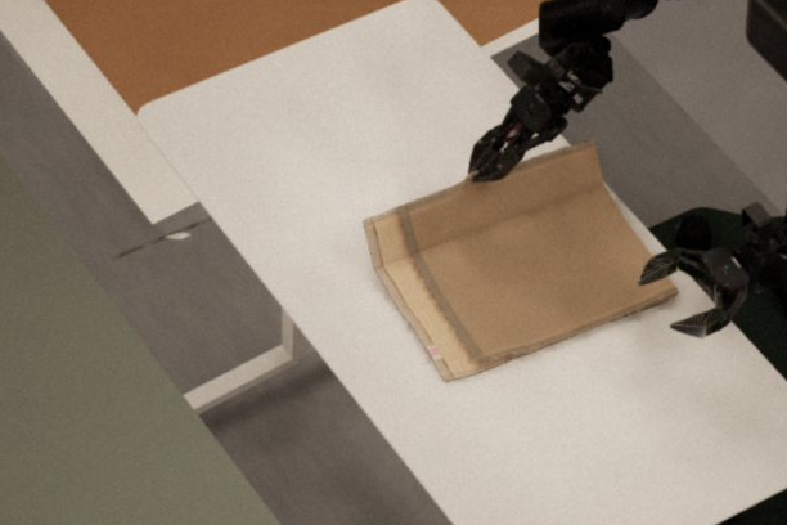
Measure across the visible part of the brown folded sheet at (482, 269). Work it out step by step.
Actual size: about 41.4 cm
Endpoints: (394, 303), (623, 216)
Size in pixels = sqrt((623 - 394)^2 + (303 - 216)^2) = 245 px
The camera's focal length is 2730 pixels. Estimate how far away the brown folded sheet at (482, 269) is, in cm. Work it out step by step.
Distance = focal length * actual size / size in pixels = 2730 * 41.4 / 245 = 461.3 cm
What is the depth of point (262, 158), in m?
4.517
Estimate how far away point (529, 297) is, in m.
4.333
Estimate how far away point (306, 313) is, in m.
4.299
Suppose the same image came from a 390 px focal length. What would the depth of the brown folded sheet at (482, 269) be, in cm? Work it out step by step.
Distance = focal length * actual size / size in pixels = 390 * 41.4 / 245 = 65.9 cm
